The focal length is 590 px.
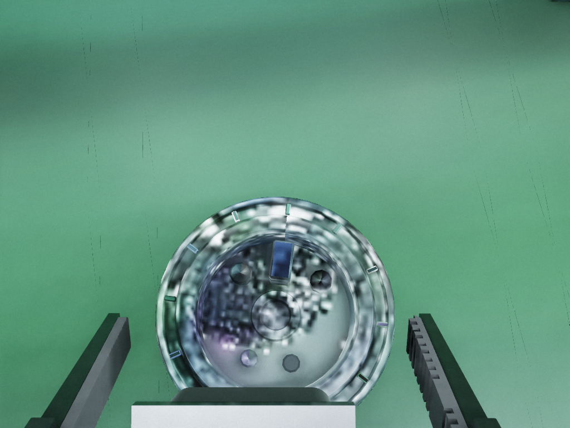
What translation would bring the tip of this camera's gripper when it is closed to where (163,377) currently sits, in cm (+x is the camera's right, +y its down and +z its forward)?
(-4.5, 3.0, 5.4)

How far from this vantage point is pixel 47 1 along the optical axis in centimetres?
29.1

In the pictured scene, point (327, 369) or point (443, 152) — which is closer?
point (327, 369)

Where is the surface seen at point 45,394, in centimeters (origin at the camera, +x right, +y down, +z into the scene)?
(-9.8, 7.4, 24.3)

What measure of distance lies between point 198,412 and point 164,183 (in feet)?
0.670

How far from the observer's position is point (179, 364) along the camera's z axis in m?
0.159

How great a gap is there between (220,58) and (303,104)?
46 millimetres

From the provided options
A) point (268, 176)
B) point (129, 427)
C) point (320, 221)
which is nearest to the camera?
point (320, 221)

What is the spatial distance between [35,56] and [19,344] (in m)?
0.135

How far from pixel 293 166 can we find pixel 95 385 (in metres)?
0.142

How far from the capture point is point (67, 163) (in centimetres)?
26.9

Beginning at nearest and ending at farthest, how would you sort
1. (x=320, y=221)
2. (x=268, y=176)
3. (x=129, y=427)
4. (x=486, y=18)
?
1. (x=320, y=221)
2. (x=129, y=427)
3. (x=268, y=176)
4. (x=486, y=18)

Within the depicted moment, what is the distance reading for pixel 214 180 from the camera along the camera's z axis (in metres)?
0.267

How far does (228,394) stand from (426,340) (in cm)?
10.5

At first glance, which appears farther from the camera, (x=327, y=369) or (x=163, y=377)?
(x=163, y=377)

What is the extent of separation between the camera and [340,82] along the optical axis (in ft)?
0.919

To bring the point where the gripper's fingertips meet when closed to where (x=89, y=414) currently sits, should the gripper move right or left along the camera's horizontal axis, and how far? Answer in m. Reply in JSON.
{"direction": "left", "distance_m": 0.045}

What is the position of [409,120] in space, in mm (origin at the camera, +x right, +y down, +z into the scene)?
(58, -44, 275)

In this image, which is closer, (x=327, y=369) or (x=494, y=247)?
(x=327, y=369)

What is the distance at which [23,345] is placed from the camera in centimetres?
24.8

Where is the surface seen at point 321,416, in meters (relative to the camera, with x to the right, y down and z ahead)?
(0.004, 0.024, 0.071)

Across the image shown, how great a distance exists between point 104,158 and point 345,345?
0.508 feet

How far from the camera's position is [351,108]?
27.7 cm

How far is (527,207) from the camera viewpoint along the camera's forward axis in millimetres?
265

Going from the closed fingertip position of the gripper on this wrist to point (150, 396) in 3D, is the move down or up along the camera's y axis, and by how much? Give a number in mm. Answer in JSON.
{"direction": "down", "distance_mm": 37}

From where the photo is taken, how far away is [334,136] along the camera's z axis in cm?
27.3

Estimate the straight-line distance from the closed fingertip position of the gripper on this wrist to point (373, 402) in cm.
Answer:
7.7
